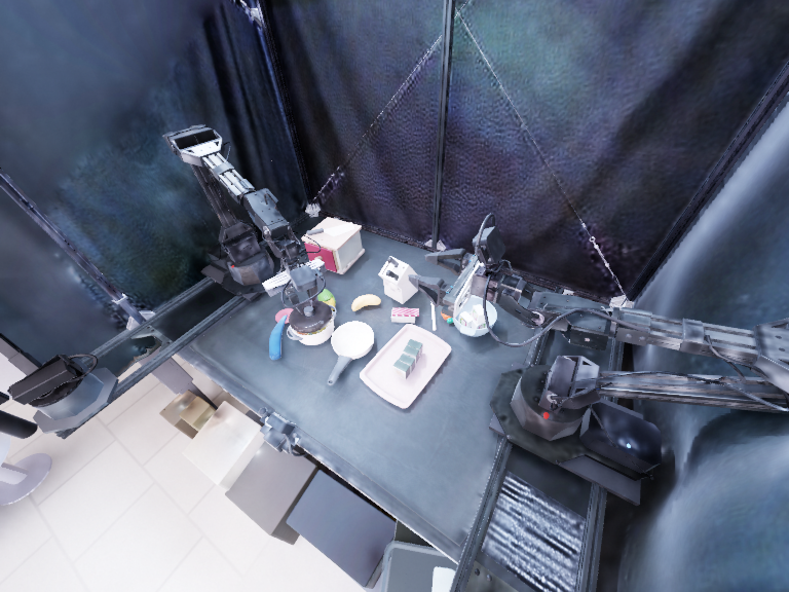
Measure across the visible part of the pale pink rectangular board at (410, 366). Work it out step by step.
True size ≈ 14.9 cm
Opposite edges: (384, 346), (428, 381)
Apparent size = √((428 − 384)² + (381 − 346)²) = 56 px
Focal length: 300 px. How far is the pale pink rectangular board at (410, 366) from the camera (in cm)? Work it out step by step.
Depth = focal length × true size ÷ apparent size = 300 × 14.9 ÷ 56 = 79.8 cm
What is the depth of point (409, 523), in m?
0.543
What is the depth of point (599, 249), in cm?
81.5
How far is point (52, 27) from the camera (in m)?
0.596
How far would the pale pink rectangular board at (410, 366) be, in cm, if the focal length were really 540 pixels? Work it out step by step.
Depth = focal length × true size ÷ apparent size = 540 × 14.9 ÷ 56 = 143.7 cm
